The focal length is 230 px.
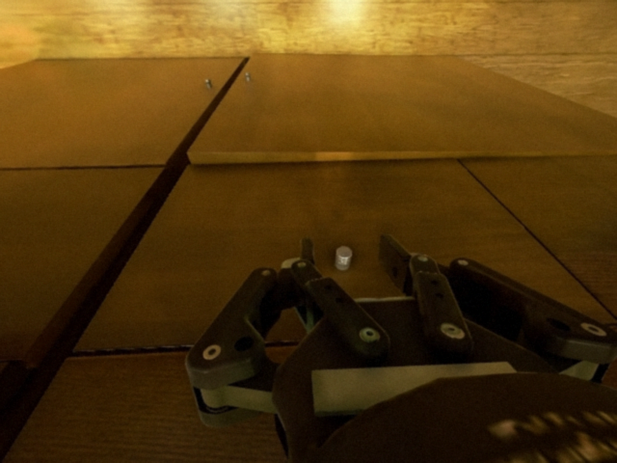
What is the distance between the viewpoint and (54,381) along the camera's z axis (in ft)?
0.424

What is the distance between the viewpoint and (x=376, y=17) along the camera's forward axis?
74.9 centimetres

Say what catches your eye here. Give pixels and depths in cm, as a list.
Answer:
- cabinet door (112, 112): 42.4 cm

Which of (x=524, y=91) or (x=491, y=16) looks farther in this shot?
(x=491, y=16)

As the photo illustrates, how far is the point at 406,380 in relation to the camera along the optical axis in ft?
0.199

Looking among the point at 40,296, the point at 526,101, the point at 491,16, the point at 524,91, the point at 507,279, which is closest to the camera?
the point at 507,279

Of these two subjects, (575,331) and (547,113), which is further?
(547,113)

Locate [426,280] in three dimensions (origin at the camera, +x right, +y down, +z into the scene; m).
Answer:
(0.049, 0.020, 0.096)

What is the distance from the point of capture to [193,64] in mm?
723

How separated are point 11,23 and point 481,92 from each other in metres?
1.355

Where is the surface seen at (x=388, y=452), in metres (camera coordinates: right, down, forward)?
(0.011, 0.031, 0.033)

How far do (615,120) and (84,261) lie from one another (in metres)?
0.770

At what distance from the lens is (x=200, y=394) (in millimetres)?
76

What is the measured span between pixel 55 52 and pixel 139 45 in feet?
0.922

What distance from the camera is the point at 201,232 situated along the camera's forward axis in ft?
0.692

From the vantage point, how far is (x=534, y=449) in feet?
0.089

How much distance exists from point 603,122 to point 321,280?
1.985 feet

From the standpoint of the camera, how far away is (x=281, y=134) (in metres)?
0.328
